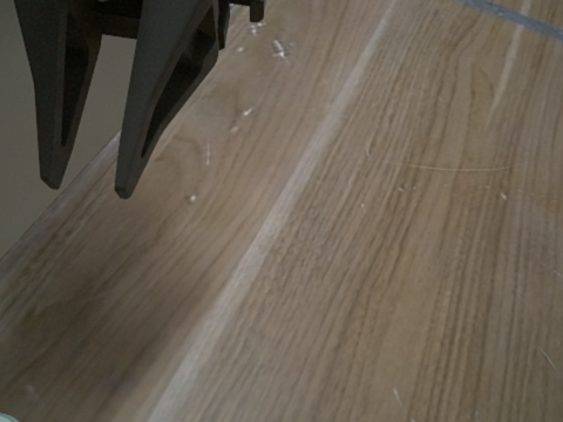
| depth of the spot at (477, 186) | 510 mm |
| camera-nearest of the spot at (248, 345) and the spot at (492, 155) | the spot at (248, 345) |
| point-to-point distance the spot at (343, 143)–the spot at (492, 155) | 110 mm |
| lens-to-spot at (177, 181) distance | 452 mm |
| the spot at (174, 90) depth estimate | 293 mm |
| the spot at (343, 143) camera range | 510 mm |
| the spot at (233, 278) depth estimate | 411 mm |
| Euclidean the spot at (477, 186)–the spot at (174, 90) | 279 mm |
